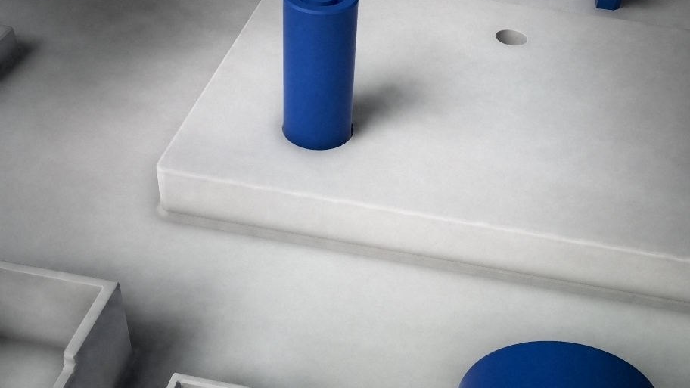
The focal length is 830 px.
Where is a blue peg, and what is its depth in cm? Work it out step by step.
Pixel: (317, 88)
Opposite edges: (282, 64), (354, 64)
Span in pixels = 354 - 282 = 72 px
True span ~ 1.6 cm
Distance from the camera = focal length * true span / span in pixels = 830 * 1.6 / 72 = 18.4 cm
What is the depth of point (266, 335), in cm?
16.5
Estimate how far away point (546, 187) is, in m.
0.19
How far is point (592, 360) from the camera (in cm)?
12.4
